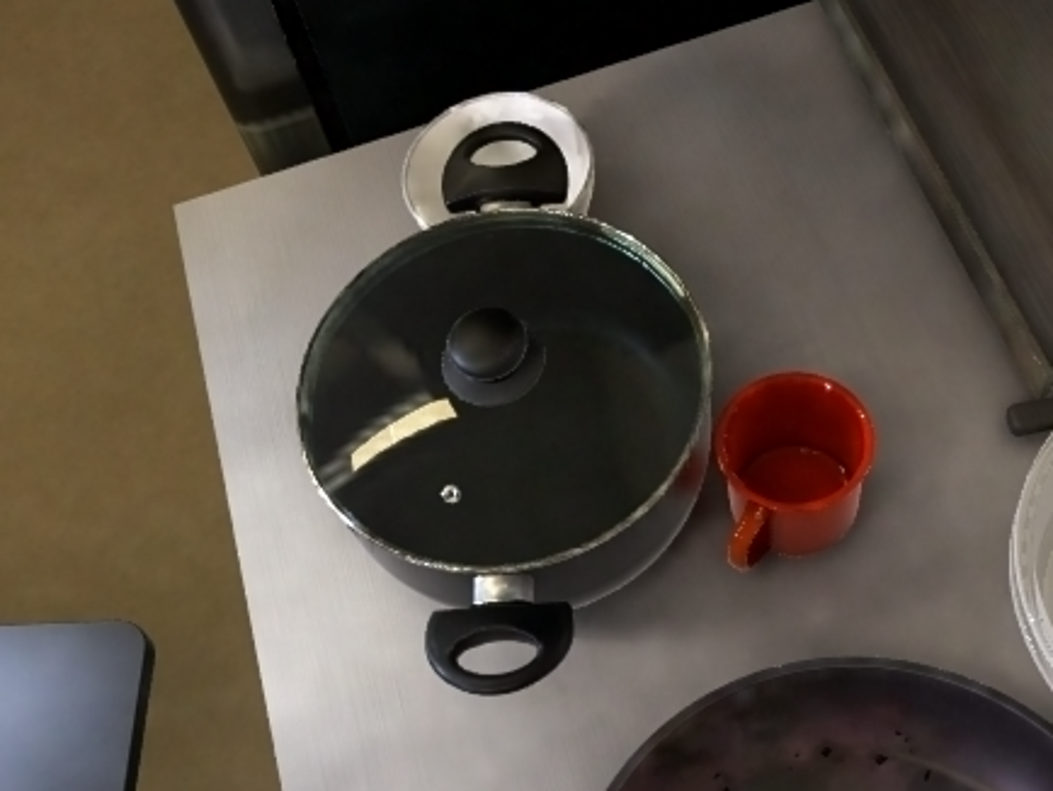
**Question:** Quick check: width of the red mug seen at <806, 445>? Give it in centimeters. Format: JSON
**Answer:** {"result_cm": 8.4}

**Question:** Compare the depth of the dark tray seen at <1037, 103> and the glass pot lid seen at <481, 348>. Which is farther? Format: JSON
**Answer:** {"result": "dark tray"}

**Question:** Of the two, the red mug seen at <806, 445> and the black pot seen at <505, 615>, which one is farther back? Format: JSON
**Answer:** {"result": "red mug"}

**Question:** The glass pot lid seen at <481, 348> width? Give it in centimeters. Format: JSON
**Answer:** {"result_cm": 24.6}

